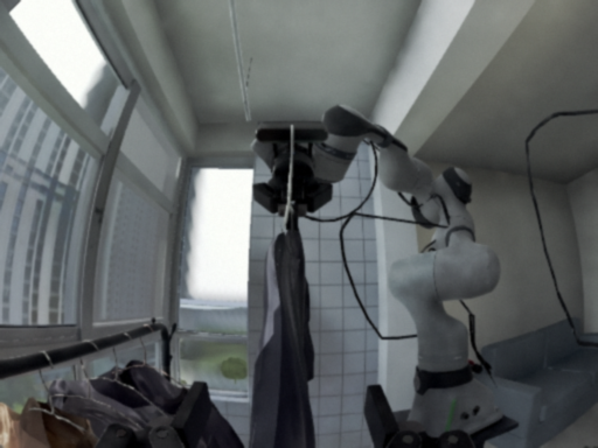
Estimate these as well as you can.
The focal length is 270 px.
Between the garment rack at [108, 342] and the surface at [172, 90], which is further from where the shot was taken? The surface at [172, 90]
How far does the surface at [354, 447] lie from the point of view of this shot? 1.42 metres
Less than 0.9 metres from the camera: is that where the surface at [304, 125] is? Yes
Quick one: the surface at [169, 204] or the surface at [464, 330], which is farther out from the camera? The surface at [169, 204]
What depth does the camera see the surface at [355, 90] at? 1.66 metres
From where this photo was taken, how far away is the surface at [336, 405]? 1.51 metres
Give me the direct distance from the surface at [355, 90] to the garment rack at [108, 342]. 1.86 metres
